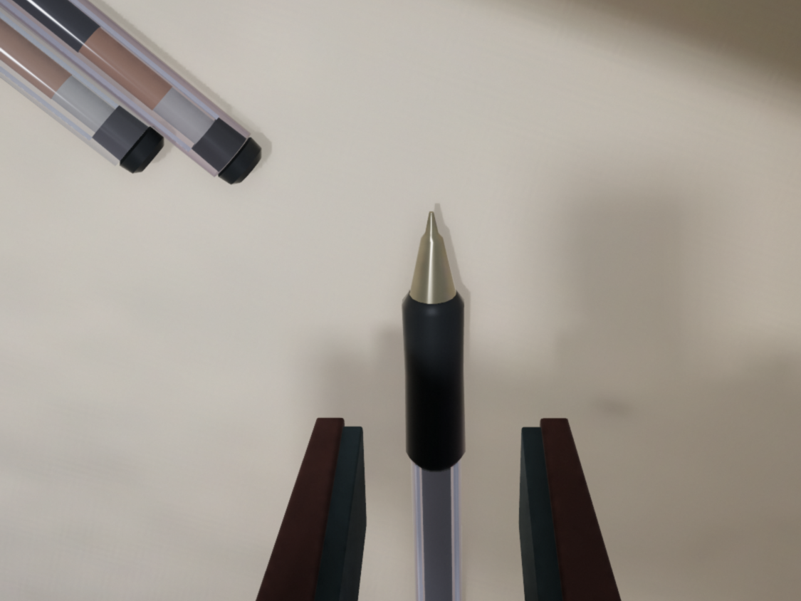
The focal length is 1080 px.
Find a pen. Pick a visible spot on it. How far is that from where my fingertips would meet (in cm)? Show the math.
Where the fingertips would meet: at (442, 482), depth: about 17.1 cm
Pen: at (433, 476), depth: about 20.7 cm
Forward = object depth - fingertip depth = 20.7 - 17.1 = 3.6 cm
Right of the fingertips: about -0.2 cm
Down from the fingertips: about 0.8 cm
Total distance = sqrt(forward^2 + right^2 + down^2) = sqrt(3.6^2 + (-0.2)^2 + 0.8^2) = 3.7 cm
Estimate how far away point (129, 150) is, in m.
0.182
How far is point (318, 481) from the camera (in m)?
0.154
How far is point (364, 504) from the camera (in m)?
0.172
